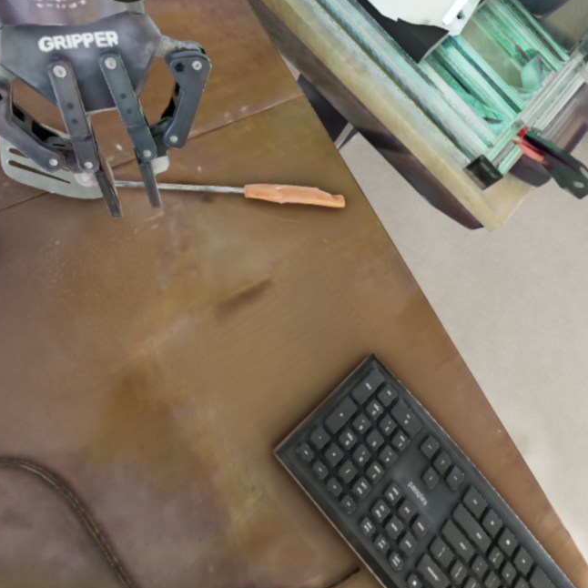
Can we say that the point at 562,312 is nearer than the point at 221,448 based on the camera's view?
No

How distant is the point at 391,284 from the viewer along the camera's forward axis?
51.0 cm

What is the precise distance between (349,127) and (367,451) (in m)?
0.526

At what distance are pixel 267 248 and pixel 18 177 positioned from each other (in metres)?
0.213

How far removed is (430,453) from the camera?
461mm

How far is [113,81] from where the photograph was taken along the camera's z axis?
274 mm

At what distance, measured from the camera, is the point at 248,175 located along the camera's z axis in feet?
1.611

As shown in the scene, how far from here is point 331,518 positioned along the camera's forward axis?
416 millimetres

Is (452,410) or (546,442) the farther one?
(546,442)

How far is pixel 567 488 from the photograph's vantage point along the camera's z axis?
138.4 centimetres

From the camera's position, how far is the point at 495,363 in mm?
1412

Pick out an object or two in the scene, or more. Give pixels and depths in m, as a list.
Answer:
- black keyboard (510, 581): 0.453 m

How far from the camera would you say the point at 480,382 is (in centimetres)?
138.3

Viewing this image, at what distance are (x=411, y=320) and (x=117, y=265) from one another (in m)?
0.289

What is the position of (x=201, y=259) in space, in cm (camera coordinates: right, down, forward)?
(-8.5, -3.2, 45.8)

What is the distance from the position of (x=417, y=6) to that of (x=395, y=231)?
0.897 m

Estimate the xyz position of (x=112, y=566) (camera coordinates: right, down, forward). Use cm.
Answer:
(-13.8, 20.8, 38.5)
